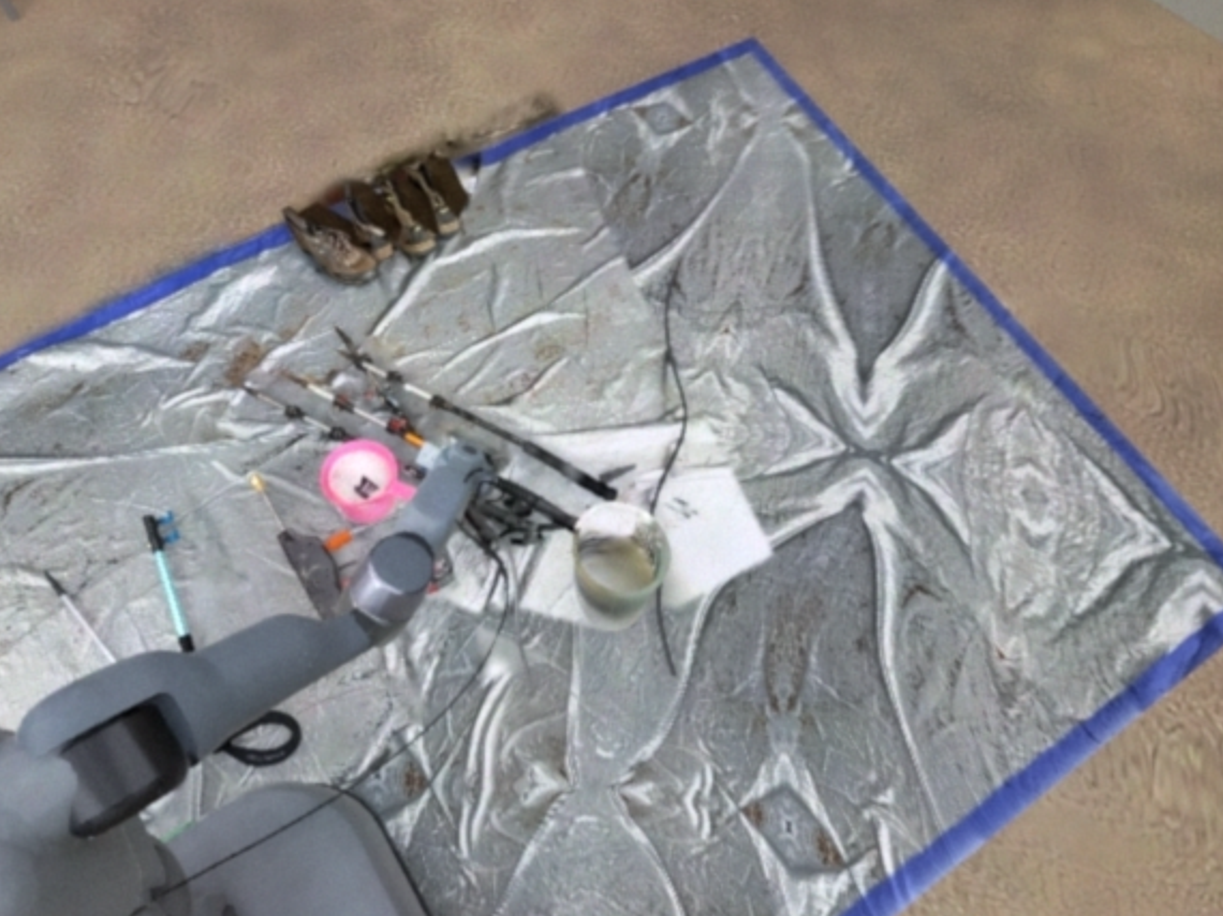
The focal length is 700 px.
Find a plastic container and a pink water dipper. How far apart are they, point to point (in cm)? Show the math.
Plastic container: pixel (612, 584), depth ≈ 143.2 cm
Pink water dipper: pixel (340, 466), depth ≈ 142.7 cm
Difference in the image plane ≈ 60.2 cm
Depth difference = 143.2 - 142.7 = 0.5 cm
Distance = √(difference in the image plane² + depth difference²) = √(60.2² + 0.5²) = 60.2 cm
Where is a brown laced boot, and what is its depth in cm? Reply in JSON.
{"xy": [335, 243], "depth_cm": 168.9}
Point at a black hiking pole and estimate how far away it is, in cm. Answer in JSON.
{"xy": [595, 485], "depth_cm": 148.9}
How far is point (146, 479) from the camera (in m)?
1.510
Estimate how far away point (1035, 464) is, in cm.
157.1
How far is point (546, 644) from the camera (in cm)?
138.2
